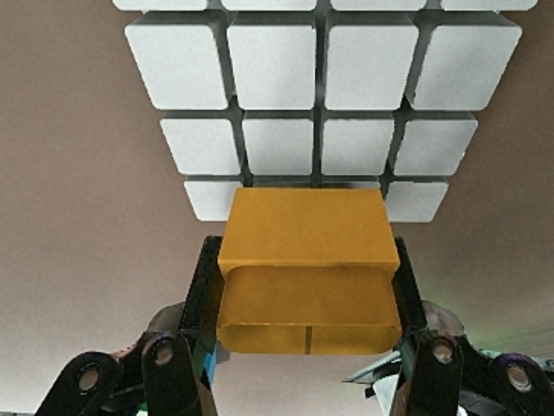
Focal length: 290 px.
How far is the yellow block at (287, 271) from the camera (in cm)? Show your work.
True span: about 6.1 cm
Opposite edges: (220, 271), (393, 271)
Span in the image = 393 - 220 = 173 px
Depth = focal length * true span / span in the image = 290 * 6.1 / 173 = 10.2 cm
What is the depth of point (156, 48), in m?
0.094
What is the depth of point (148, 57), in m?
0.096
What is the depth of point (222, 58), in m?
0.101
